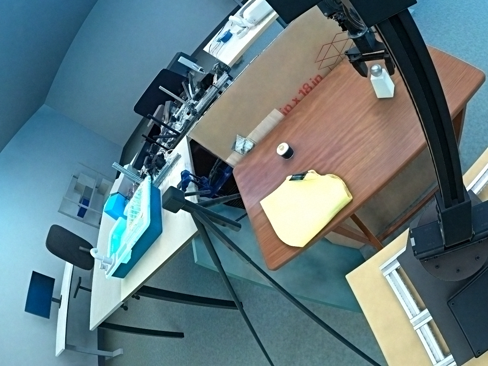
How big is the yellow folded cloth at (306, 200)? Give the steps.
True span ~ 16.6 cm
Endpoints: (274, 230), (335, 175)
Apparent span = sqrt((335 - 274)**2 + (230 - 175)**2) = 82 px
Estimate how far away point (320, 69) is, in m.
0.579
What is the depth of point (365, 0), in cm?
8.1
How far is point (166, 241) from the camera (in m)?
0.766
